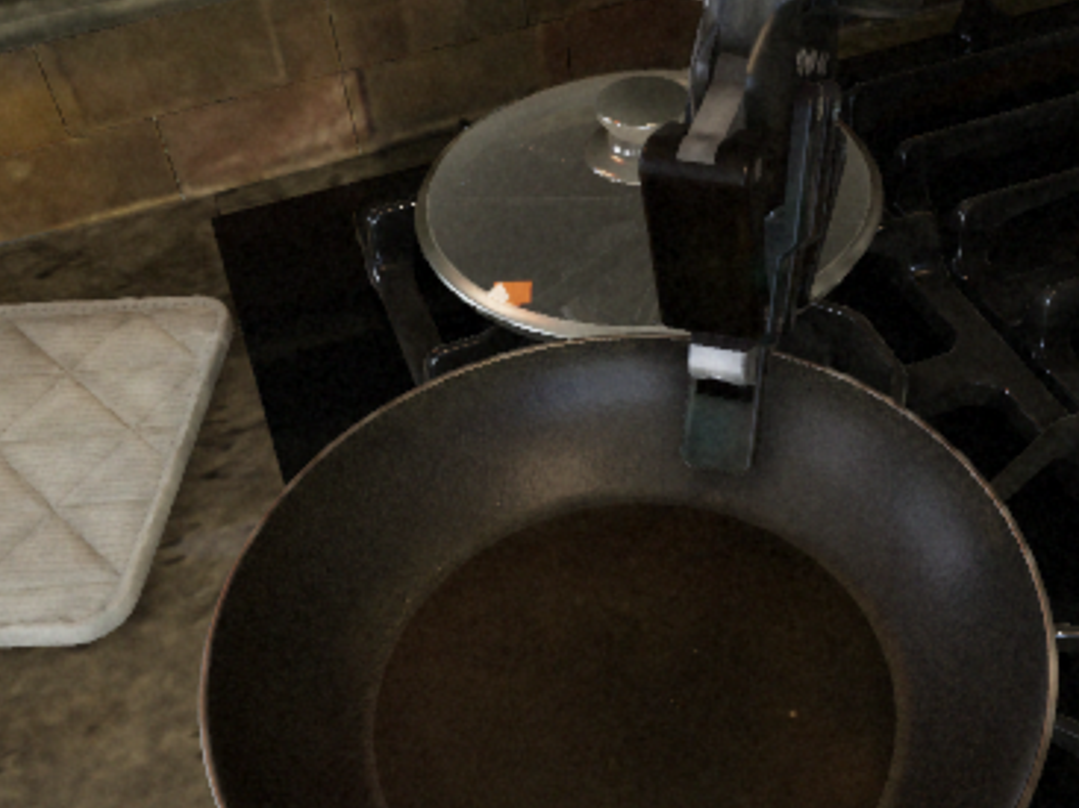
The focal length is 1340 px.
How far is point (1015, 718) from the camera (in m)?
0.313
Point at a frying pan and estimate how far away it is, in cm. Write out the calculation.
Position in the image: (507, 712)
Edges: (203, 658), (1052, 723)
Apparent size = √((1052 - 203)² + (723 - 658)²) = 851 px
Physical size ≈ 20.2 cm
Depth = focal length × physical size / apparent size = 1340 × 20.2 / 851 = 31.8 cm
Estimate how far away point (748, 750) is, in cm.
33.7
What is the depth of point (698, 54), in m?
0.322
